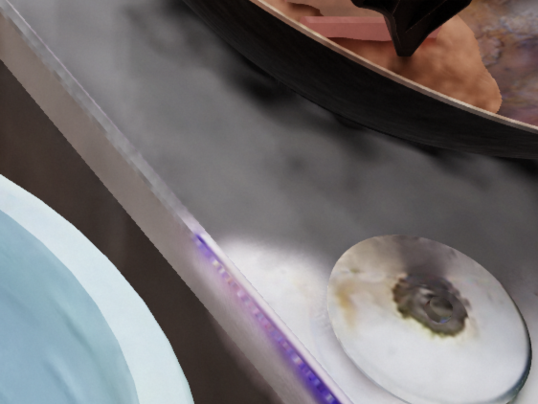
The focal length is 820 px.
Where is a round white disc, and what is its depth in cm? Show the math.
Pixel: (459, 345)
Edge pixels: (331, 272), (527, 378)
Apparent span = sqrt((527 - 331)^2 + (378 - 272)^2) = 223 px
Actual span: about 10.8 cm
Distance from the camera = focal length * actual span / apparent span = 820 * 10.8 / 223 = 39.7 cm
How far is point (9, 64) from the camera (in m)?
0.448
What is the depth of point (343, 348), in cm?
38.7
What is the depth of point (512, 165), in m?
0.535
